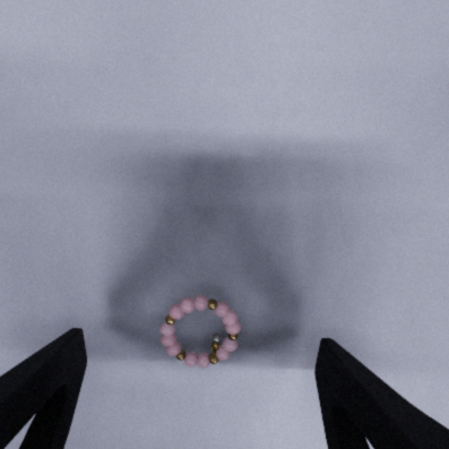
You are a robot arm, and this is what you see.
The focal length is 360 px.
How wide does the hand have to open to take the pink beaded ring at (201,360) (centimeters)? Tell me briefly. About 2.4 centimetres.
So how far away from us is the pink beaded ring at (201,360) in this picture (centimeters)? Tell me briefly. I'd say 11.7 centimetres.
